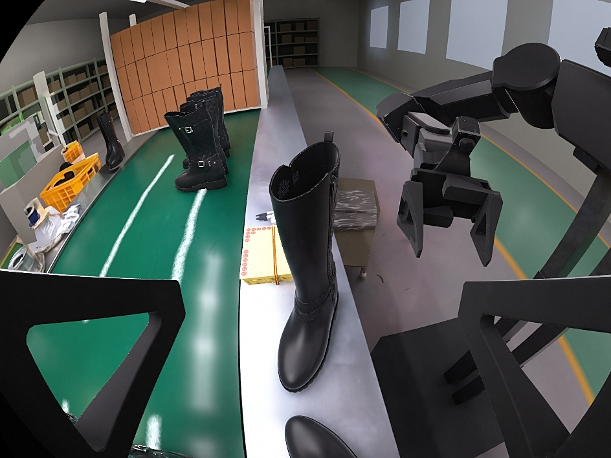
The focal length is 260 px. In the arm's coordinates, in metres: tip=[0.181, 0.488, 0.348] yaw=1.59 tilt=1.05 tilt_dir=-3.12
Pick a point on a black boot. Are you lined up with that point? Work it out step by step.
Black boot: pixel (308, 255)
Going straight down, the gripper lands at: (328, 428)
Offset right in the image ~ -0.022 m
Offset up in the image ~ 0.165 m
Image right, in the arm's axes = (cos(yaw), sin(yaw)) = (cos(1.59), sin(1.59)) = (-0.019, 1.000)
Image up, in the arm's axes = (-sin(yaw), cos(yaw)) = (-1.000, -0.019)
Move = offset right * image right + offset up * image up = -0.022 * (-0.019, 1.000) + 0.165 * (-1.000, -0.019) = (-0.165, -0.025) m
Goal = tip + move = (0.181, 0.488) + (-0.165, -0.025) = (0.016, 0.463) m
Distance to move = sqrt((-0.165)**2 + (-0.025)**2) = 0.167 m
Lined up (within 0.02 m)? 0.167 >= 0.02, so no
